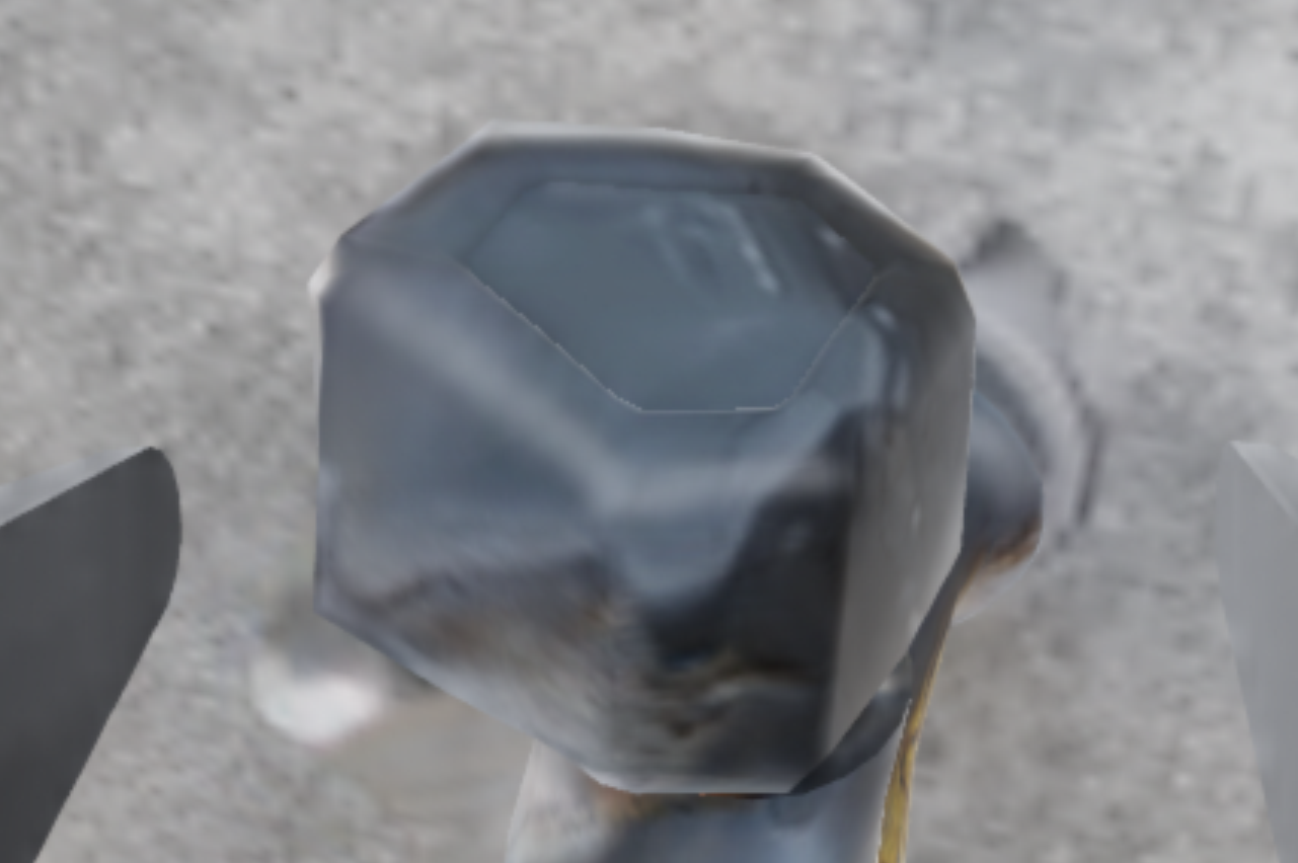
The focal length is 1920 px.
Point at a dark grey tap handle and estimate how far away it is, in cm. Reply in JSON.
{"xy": [682, 478], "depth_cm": 7.4}
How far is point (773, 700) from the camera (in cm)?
8.2
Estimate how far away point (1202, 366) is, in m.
0.143
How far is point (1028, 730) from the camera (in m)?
0.160
